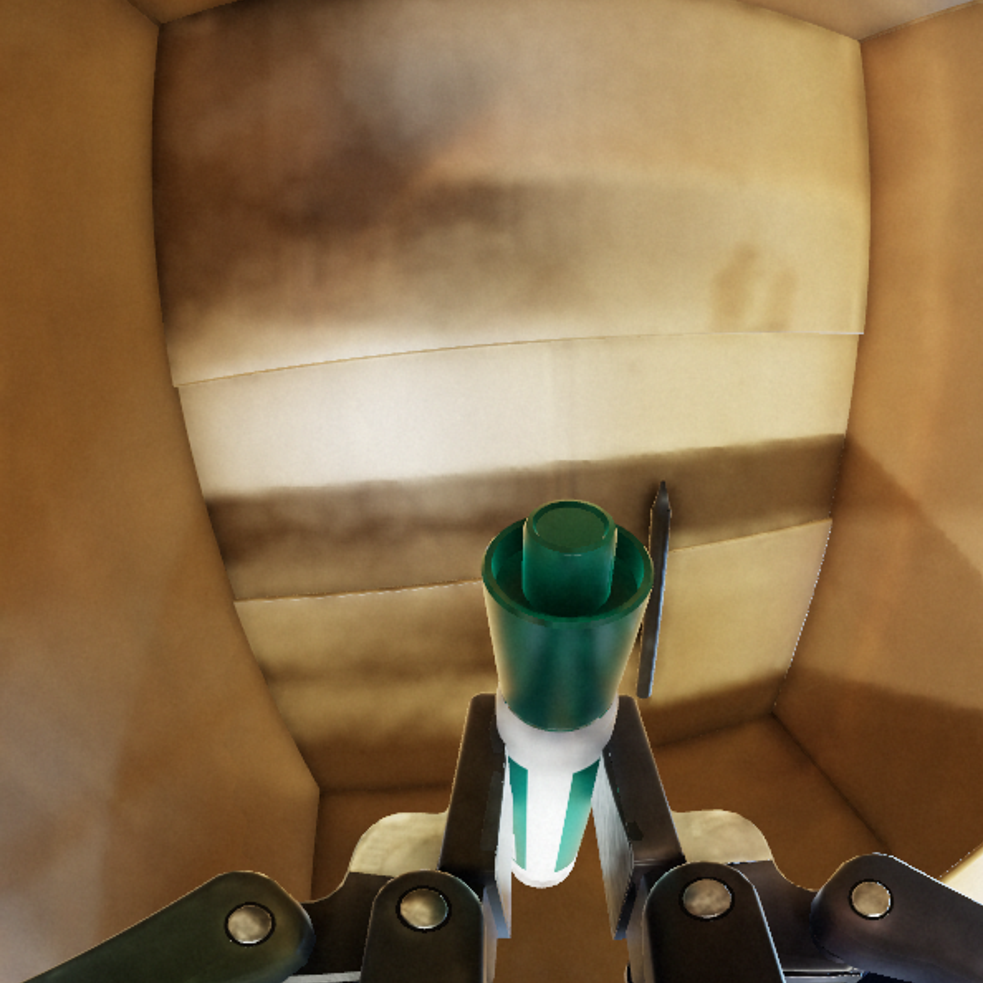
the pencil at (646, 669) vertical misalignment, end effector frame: 114 mm down
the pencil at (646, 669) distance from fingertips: 218 mm
